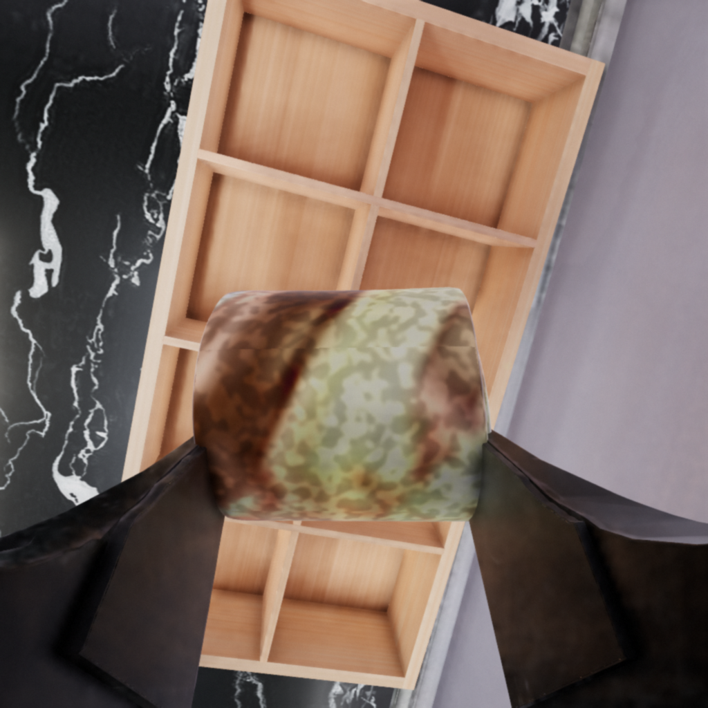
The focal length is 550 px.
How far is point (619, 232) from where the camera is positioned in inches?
12.16

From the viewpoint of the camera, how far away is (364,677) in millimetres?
277

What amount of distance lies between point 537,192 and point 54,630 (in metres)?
0.24

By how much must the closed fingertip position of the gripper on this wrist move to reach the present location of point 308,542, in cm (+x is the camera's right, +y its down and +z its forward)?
(-2.2, 9.0, 16.7)

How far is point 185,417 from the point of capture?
287mm

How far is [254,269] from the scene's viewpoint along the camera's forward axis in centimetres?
27.6

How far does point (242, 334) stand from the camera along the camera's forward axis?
5.24 inches

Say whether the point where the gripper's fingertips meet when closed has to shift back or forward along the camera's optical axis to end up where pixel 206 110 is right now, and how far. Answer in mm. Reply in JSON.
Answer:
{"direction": "forward", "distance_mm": 68}

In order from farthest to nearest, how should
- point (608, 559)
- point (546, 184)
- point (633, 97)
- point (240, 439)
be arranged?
point (633, 97) → point (546, 184) → point (240, 439) → point (608, 559)

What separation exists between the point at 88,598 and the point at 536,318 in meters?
0.31

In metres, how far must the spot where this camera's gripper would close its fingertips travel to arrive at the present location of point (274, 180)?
0.12

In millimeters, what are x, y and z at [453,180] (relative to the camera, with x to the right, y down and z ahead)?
(51, -88, 279)

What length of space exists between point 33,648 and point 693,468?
24.6 cm

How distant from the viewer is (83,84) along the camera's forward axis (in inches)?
9.98

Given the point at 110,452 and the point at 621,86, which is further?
the point at 621,86

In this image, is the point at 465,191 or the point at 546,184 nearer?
the point at 546,184

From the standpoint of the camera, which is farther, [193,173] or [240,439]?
[193,173]

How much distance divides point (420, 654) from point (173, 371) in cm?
19.0

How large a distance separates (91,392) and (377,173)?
182 mm

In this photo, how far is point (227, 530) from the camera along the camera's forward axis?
11.95 inches

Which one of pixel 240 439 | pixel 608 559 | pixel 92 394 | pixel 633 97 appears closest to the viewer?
pixel 608 559

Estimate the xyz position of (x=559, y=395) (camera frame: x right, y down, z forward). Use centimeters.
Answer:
(12.7, 2.6, 34.0)

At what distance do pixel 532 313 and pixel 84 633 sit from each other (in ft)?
1.01

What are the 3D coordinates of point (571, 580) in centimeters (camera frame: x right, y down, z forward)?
(3.2, 3.3, 8.0)

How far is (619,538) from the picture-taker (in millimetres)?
69

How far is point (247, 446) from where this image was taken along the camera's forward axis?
124mm

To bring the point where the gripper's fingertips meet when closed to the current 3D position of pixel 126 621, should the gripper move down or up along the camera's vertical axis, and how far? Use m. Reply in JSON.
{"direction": "down", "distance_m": 0.024}
